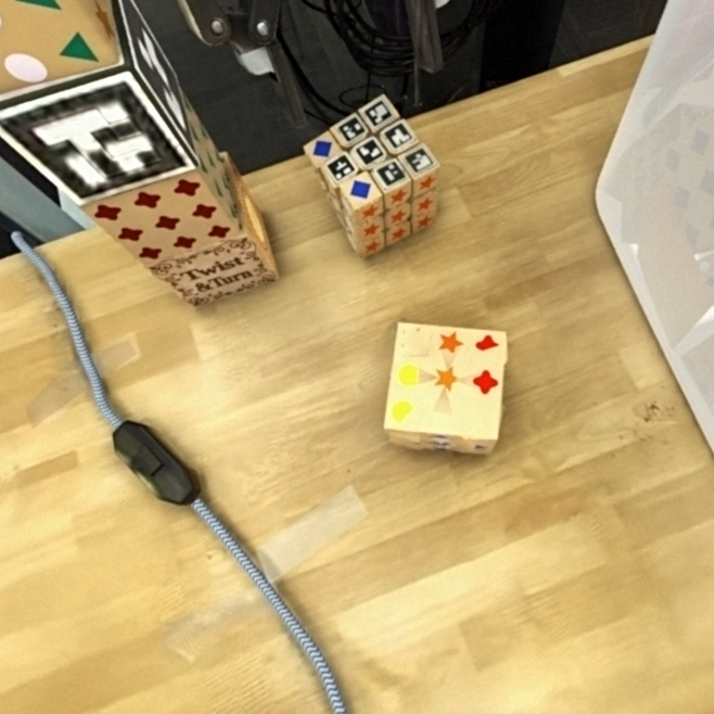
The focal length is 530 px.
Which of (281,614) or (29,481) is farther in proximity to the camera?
(29,481)

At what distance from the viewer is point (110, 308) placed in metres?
0.363

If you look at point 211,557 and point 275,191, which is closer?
point 211,557

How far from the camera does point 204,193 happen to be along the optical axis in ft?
0.853

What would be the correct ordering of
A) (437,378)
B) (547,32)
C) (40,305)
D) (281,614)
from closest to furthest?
(437,378)
(281,614)
(40,305)
(547,32)

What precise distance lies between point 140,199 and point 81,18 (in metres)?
0.084

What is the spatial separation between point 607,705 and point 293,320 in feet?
0.905

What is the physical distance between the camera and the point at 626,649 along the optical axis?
0.253 m

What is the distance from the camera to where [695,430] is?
28.1cm

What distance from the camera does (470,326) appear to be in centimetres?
32.1

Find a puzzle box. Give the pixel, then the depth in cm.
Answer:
[214, 267], 31.7 cm

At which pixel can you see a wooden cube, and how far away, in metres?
(437, 405), 0.252 metres

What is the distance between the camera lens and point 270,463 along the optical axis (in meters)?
0.314

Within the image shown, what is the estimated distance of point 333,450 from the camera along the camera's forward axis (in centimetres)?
31.0

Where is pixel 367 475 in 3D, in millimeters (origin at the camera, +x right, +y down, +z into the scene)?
(7, 70, 303)

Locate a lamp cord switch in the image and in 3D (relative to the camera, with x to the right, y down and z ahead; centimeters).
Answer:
(139, 444), at (-12.1, 5.1, 31.2)

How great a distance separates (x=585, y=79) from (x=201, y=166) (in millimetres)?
281

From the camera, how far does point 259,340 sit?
1.115 ft

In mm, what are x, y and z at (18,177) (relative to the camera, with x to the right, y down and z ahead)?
(-599, -319, 1036)

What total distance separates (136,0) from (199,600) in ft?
5.550
